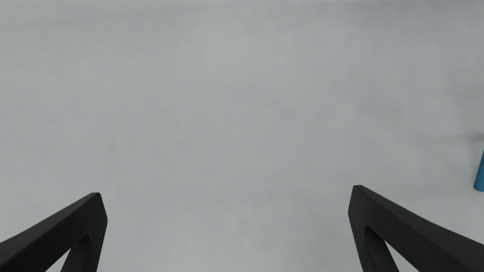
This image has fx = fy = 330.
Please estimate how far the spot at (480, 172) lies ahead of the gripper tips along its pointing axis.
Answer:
18.5 cm
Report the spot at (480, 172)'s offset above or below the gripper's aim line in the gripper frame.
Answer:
down 13.3 cm
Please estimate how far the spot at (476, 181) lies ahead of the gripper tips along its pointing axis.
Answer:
18.7 cm
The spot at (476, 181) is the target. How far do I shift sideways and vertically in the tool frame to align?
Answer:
right 27.4 cm, down 14.6 cm
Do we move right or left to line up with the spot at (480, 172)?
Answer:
right
